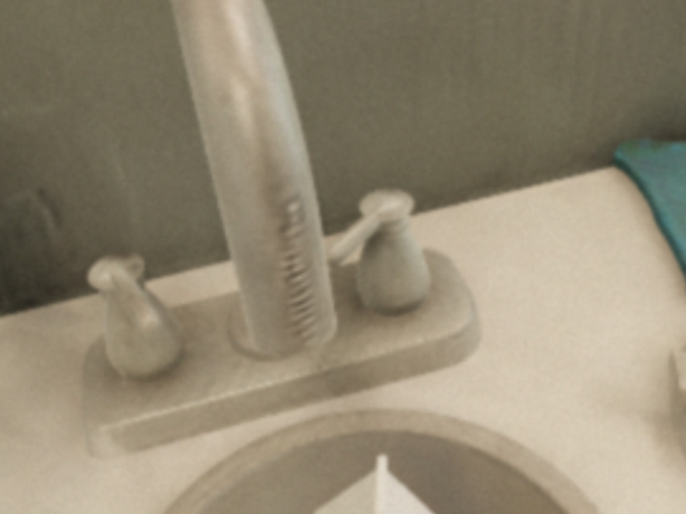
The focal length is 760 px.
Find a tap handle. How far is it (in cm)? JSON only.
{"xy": [135, 310], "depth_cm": 23.9}
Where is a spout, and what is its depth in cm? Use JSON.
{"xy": [284, 198], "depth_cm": 15.0}
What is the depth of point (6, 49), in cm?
26.6
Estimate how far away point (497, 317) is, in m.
0.304
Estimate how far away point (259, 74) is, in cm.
14.6
